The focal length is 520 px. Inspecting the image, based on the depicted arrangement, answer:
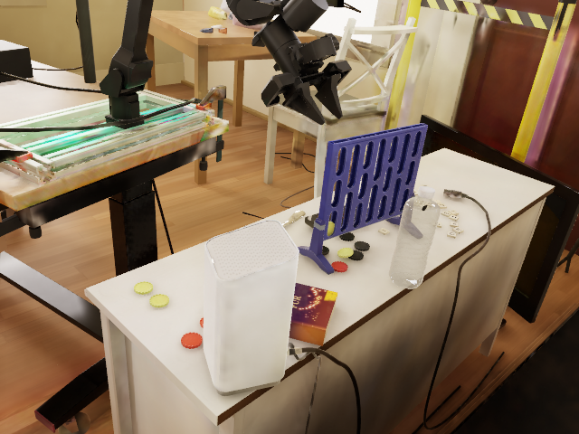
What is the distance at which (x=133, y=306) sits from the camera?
845 mm

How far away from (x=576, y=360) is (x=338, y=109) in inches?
54.62

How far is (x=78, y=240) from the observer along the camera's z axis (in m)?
2.130

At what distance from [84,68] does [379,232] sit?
1039 mm

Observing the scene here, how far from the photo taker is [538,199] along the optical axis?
138.8 centimetres

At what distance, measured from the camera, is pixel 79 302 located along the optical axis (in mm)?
1612

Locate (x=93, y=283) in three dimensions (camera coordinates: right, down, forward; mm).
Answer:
(-718, 244, 1890)

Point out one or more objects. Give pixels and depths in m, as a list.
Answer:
- blue game board (405, 177): 1.065 m
- clear water bottle (417, 223): 0.882 m
- dark cord (459, 194): 1.313 m
- white router (232, 321): 0.632 m
- red chip (195, 341): 0.778 m

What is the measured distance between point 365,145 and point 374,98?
157.9 cm

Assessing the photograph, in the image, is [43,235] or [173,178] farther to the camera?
[173,178]

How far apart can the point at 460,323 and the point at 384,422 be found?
0.328 metres

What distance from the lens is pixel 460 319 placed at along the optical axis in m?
1.319

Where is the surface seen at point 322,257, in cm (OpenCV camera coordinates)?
(6.3, 7.7, 98.8)

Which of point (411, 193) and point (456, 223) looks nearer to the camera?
point (411, 193)

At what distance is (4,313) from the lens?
5.606 ft

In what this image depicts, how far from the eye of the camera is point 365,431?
1129 mm

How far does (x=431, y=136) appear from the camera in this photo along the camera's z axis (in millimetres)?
2168

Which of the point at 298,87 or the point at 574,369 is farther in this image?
the point at 574,369
